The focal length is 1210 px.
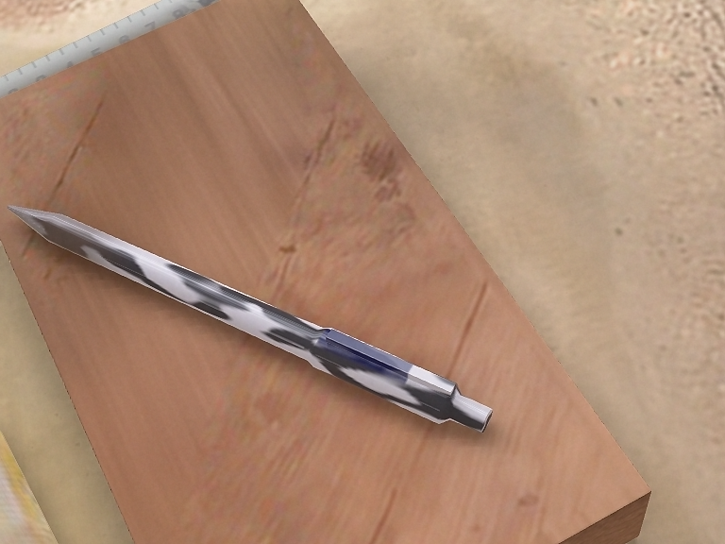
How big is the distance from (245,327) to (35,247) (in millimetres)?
67

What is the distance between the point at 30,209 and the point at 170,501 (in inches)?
3.63

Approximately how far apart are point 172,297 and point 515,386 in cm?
8.9

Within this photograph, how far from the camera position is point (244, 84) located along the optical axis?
1.138 ft

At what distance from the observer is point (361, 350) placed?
0.285 metres

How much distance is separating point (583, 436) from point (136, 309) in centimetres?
11.6

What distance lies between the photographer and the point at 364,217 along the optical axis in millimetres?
318

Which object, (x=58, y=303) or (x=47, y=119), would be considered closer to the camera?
(x=58, y=303)

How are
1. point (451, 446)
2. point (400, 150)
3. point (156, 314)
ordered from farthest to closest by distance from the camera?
point (400, 150) > point (156, 314) > point (451, 446)

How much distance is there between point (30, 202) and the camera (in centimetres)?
33.1

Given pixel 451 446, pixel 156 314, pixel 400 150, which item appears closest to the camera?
pixel 451 446

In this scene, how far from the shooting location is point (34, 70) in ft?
1.307

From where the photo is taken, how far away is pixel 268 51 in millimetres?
353

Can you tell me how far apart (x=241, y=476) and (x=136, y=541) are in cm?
2.8

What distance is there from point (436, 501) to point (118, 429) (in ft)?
0.258

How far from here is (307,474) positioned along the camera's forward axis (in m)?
0.281

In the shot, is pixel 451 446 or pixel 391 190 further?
pixel 391 190

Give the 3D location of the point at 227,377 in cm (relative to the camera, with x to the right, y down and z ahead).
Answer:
(-3.3, 2.6, 29.7)

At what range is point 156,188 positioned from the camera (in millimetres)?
330

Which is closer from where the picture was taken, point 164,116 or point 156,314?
point 156,314

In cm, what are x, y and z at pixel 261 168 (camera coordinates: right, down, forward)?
(-2.8, -2.8, 33.0)

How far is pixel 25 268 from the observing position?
12.59 inches

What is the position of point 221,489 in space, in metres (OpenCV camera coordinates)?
(-0.033, 0.050, 0.281)
